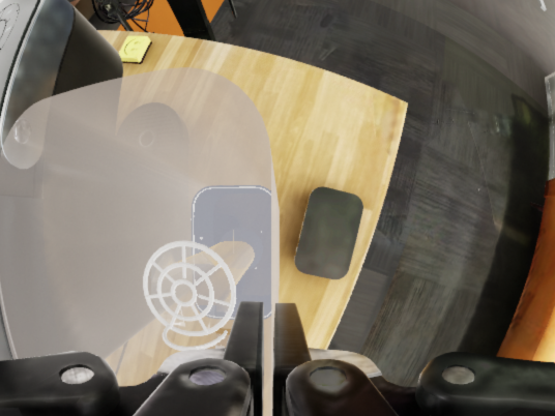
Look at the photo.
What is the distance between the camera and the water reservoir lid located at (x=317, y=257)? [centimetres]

34.9

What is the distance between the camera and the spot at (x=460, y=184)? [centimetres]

111.8

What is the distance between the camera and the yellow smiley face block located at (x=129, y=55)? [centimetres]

36.9

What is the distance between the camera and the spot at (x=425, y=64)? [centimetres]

113.7

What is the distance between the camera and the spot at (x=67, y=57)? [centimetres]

11.5

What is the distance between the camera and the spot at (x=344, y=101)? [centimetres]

38.6

